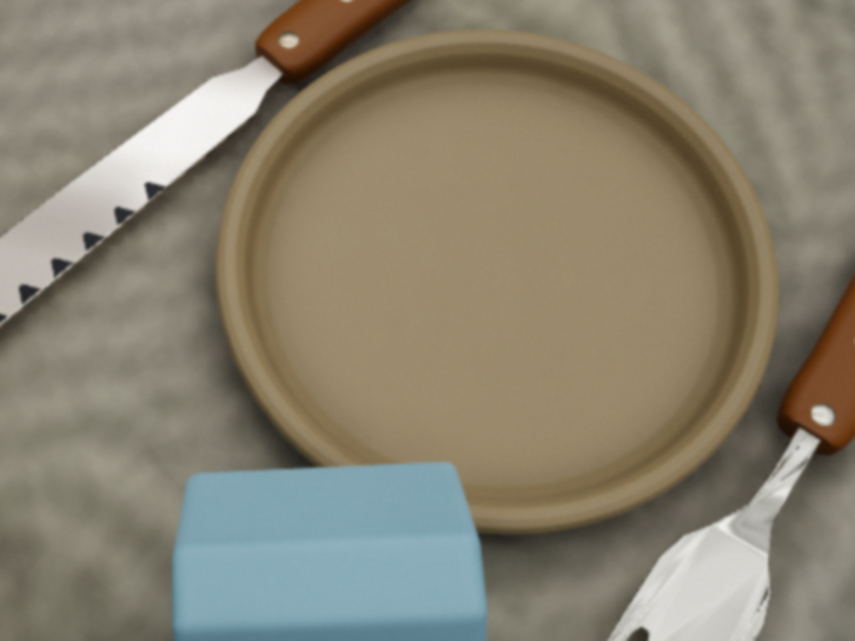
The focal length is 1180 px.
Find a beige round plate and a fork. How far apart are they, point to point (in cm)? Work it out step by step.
Beige round plate: pixel (553, 287), depth ≈ 27.0 cm
Fork: pixel (695, 615), depth ≈ 24.3 cm
Offset in the image plane ≈ 7.3 cm
Depth offset = 27.0 - 24.3 = 2.7 cm
Straight-line distance = √(offset in the image plane² + depth offset²) = √(7.3² + 2.7²) = 7.8 cm
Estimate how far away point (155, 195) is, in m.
0.28
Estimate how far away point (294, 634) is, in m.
0.17
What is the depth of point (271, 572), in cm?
17.5
